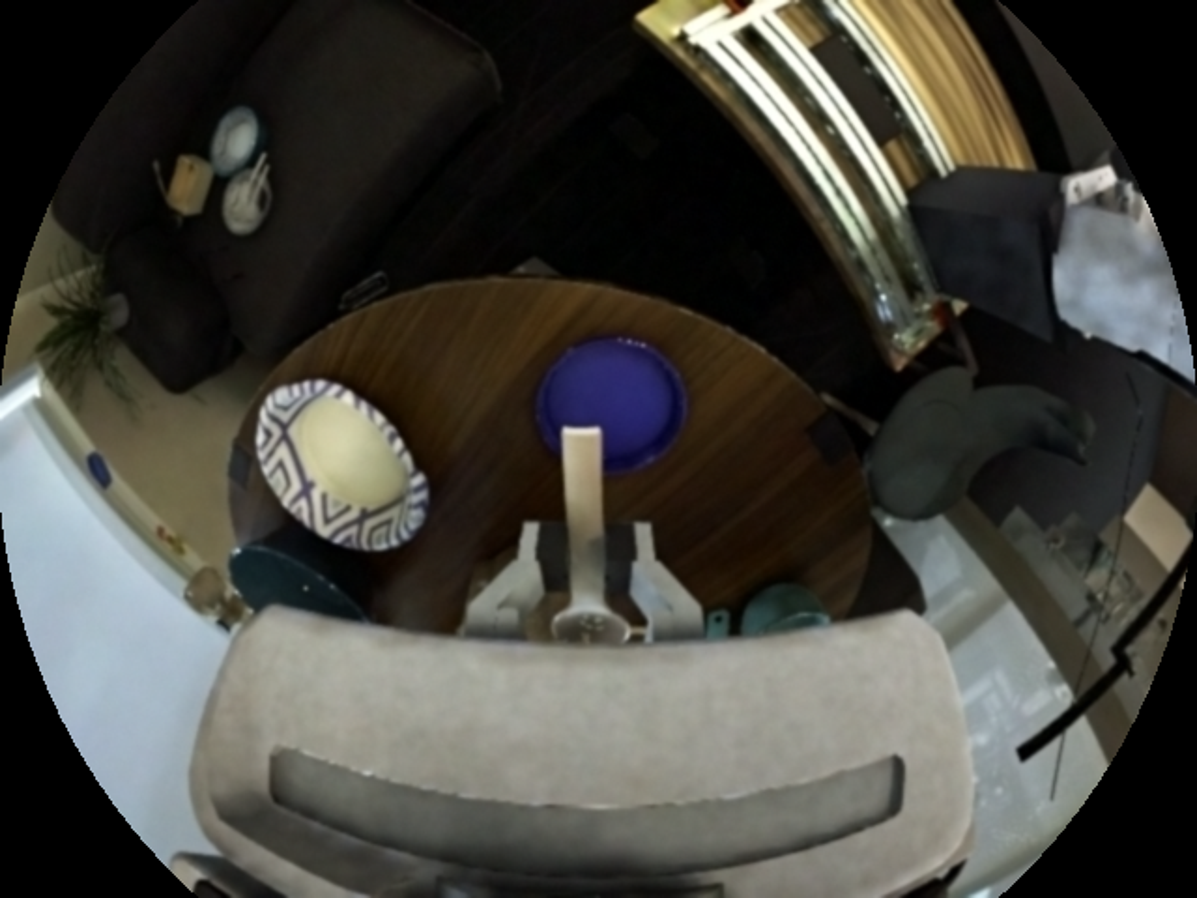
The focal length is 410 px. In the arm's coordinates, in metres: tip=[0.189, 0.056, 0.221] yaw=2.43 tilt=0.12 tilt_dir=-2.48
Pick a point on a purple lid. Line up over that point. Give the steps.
Purple lid: pixel (616, 378)
Where the gripper would land: (586, 373)
Offset right in the picture ≈ 0.019 m
Offset up in the picture ≈ -0.005 m
Picture right, in the arm's axes = (cos(yaw), sin(yaw)) = (cos(2.43), sin(2.43)) = (-0.757, 0.653)
Picture up, in the arm's axes = (-sin(yaw), cos(yaw)) = (-0.653, -0.757)
Move = offset right × picture right + offset up × picture up = 0.019 × (-0.757, 0.653) + (-0.005) × (-0.653, -0.757) = (-0.011, 0.016) m
New position = tip + move = (0.189, 0.056) + (-0.011, 0.016) = (0.178, 0.072) m
Length of the move = √((-0.011)² + 0.016²) = 0.019 m
Lined up already (within 0.02 m)? 0.019 < 0.02, so yes
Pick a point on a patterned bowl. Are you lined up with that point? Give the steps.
Patterned bowl: pixel (305, 423)
Where the gripper would land: (586, 373)
Offset right in the picture ≈ -0.226 m
Offset up in the picture ≈ -0.032 m
Picture right, in the arm's axes = (cos(yaw), sin(yaw)) = (cos(2.43), sin(2.43)) = (-0.757, 0.653)
Picture up, in the arm's axes = (-sin(yaw), cos(yaw)) = (-0.653, -0.757)
Move = offset right × picture right + offset up × picture up = -0.226 × (-0.757, 0.653) + (-0.032) × (-0.653, -0.757) = (0.192, -0.123) m
New position = tip + move = (0.189, 0.056) + (0.192, -0.123) = (0.381, -0.067) m
Length of the move = √(0.192² + (-0.123)²) = 0.228 m
Lined up (within 0.02 m)? 0.228 ≥ 0.02, so no
